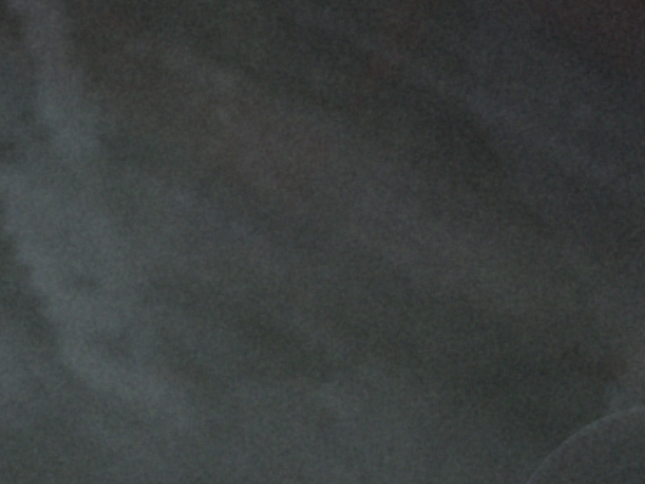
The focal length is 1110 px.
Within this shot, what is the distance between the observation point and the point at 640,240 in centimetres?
27.0

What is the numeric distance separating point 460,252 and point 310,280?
0.04 metres

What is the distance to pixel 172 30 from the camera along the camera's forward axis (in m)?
0.26

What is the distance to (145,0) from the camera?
0.865 ft

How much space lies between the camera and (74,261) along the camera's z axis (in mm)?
262

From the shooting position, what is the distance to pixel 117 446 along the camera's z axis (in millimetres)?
262

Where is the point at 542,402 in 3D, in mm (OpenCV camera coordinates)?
(54, 39, 268)

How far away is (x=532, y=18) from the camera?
26.9 cm

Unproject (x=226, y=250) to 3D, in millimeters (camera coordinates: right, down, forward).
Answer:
(-23, 2, 264)

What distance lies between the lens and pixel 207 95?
0.26 m

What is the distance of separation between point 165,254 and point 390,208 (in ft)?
0.18

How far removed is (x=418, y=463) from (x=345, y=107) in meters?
0.09

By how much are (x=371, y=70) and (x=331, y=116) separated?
0.57 inches

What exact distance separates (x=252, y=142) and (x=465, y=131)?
51 mm

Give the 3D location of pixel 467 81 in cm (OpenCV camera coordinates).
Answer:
(3.5, -3.8, 26.8)

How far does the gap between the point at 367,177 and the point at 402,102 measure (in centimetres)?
2.0

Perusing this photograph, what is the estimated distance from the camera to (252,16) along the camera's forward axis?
0.27m

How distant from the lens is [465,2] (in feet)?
0.88
